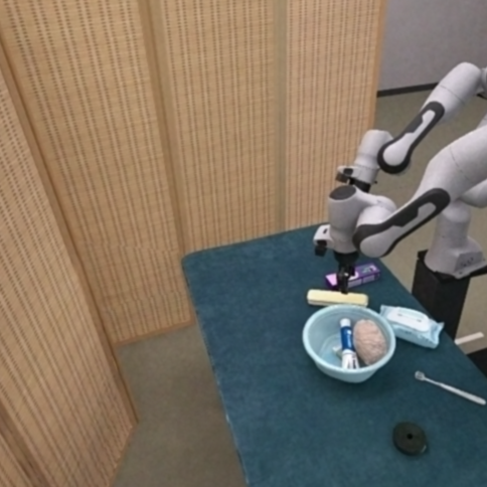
**Could you tell me the width of the black round disc at (408, 442)? Tell me briefly.**
I'd say 0.3ft.

**What's the camera depth reading for the black round disc at (408, 442)? Tell me briefly.**
3.6ft from the camera.

**Measure how far the wet wipes pack at (407, 326) and the bath puff at (365, 347) are from each other. Tell me briefly.**
That's roughly 0.6ft.

